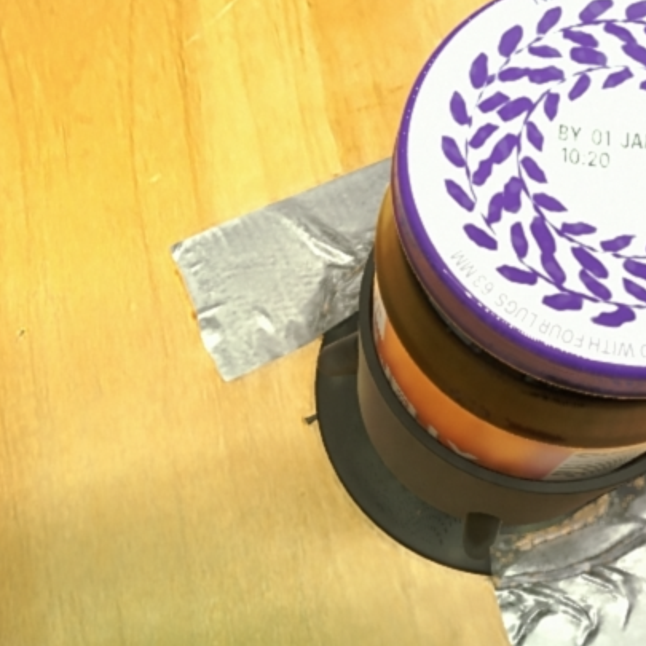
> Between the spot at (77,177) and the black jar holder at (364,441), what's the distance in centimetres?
13.0
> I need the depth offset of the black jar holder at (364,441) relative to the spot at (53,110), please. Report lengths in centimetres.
-5.1
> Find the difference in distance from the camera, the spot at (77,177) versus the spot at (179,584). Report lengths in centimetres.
4.3
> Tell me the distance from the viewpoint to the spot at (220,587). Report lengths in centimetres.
23.6
